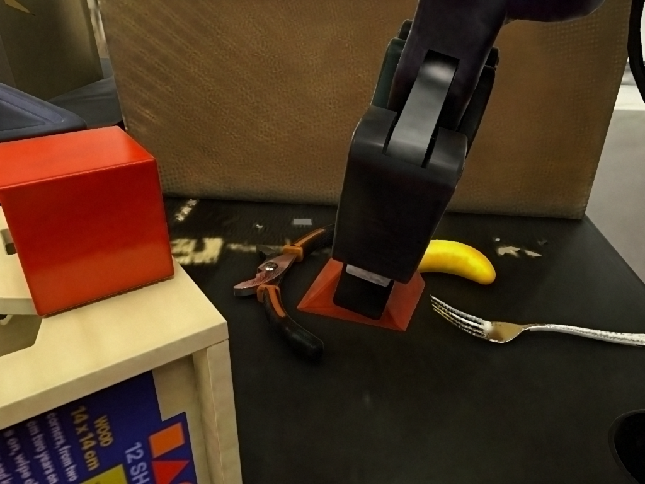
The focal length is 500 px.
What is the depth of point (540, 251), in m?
0.486
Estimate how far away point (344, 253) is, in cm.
15.7
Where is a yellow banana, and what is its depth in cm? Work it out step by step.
Position in the image: (465, 267)
Edge pixels: (456, 274), (461, 243)
Span in pixels = √((461 - 456)² + (274 - 243)²) = 31 px
Actual span ≈ 2.8 cm
Distance from the camera = focal length · actual span / span in pixels = 500 · 2.8 / 31 = 45.2 cm
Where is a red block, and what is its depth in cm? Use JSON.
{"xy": [60, 233], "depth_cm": 15.7}
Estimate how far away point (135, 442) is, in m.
0.183
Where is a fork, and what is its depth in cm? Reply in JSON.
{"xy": [495, 328], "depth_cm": 38.0}
